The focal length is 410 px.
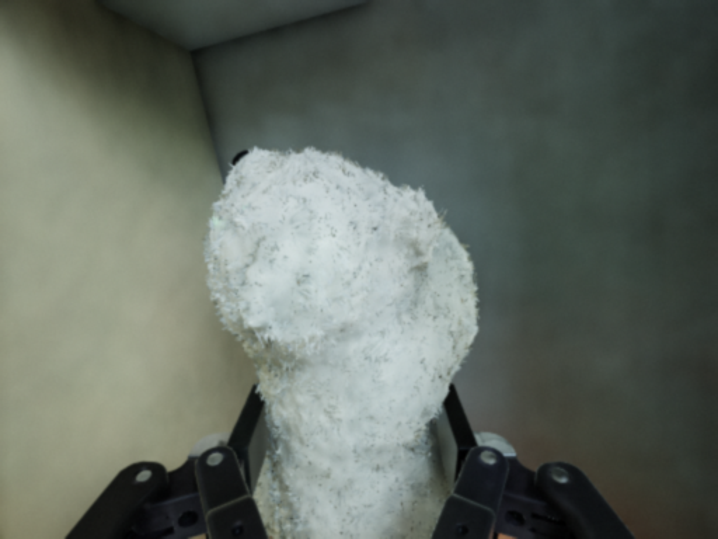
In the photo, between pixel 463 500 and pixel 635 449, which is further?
pixel 635 449

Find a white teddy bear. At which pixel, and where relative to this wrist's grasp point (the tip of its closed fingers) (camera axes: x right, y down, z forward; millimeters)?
[398,291], offset (15, -46, -39)

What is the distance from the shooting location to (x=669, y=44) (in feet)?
0.68

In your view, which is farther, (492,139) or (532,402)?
(532,402)

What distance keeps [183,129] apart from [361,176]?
14.6cm

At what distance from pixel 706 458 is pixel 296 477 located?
27.1 cm

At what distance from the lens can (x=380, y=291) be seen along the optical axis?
0.12m

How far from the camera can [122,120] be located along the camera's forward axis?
17.8cm

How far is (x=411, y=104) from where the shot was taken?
0.758 ft

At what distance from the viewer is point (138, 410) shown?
16.1cm

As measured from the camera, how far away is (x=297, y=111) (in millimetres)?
241

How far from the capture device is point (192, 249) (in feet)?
0.70

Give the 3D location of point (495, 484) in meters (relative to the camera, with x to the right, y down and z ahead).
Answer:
(0.037, 0.058, 0.110)

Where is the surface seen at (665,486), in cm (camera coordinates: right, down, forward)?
(19.8, 14.0, 26.2)

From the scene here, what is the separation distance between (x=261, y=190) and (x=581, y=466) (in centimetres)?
27.7

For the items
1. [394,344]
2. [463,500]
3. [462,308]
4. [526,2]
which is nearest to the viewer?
[463,500]

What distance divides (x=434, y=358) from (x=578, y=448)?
0.632 feet

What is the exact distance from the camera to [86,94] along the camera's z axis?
0.524 feet
